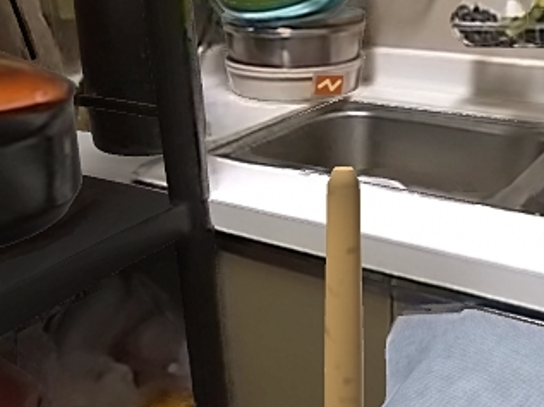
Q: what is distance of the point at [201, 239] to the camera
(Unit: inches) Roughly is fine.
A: 30 inches.
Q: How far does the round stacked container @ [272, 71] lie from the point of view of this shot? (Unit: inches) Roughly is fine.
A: 44 inches.
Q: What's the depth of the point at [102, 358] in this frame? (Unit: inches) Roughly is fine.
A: 34 inches.
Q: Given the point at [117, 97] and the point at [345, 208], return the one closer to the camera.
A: The point at [345, 208].
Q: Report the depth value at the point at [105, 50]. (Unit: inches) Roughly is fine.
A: 34 inches.
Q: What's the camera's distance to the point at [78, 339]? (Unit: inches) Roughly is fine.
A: 34 inches.
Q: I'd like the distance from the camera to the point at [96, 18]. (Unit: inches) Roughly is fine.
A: 34 inches.
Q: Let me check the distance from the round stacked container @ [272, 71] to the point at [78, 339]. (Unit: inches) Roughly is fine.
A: 20 inches.
